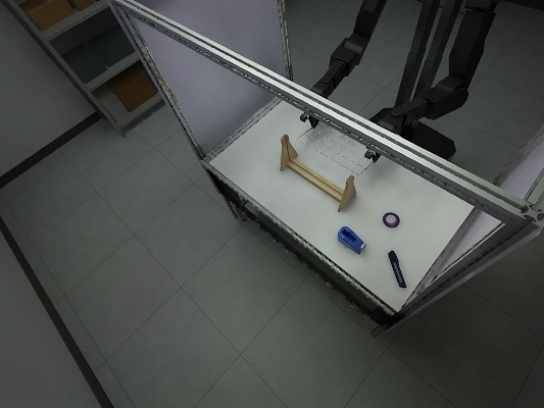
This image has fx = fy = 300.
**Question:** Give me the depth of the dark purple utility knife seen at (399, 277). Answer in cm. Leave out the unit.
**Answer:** 111

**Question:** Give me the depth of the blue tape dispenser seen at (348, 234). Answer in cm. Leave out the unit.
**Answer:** 120

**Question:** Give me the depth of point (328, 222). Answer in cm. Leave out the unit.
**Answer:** 127

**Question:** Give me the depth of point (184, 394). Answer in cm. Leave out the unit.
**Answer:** 171

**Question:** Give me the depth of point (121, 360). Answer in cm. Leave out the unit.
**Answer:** 185

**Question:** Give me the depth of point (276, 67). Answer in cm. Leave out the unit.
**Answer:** 165

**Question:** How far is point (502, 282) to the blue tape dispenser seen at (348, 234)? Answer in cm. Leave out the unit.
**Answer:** 125

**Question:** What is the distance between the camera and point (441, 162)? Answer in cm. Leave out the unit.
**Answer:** 47

